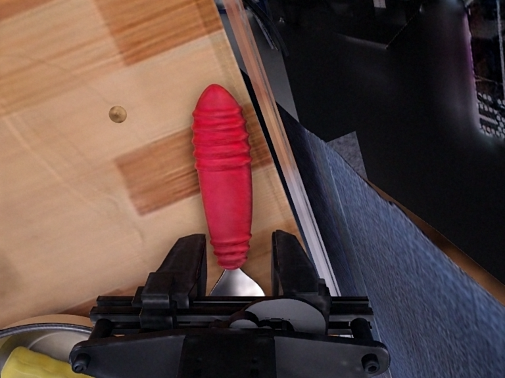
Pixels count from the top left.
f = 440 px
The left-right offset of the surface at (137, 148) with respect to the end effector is 4.2cm left.
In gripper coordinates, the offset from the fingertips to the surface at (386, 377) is 9.1cm right, 11.8cm down and 3.7cm forward.
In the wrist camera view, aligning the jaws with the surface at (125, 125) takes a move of 4.6cm left and 5.7cm up.
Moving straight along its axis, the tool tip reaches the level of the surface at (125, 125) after 0.5cm.
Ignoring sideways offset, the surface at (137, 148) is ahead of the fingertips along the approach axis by 0.6cm.
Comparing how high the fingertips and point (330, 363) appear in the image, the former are higher.
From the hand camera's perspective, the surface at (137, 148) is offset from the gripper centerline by 4.6cm up.
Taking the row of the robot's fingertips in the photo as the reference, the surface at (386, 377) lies below it.
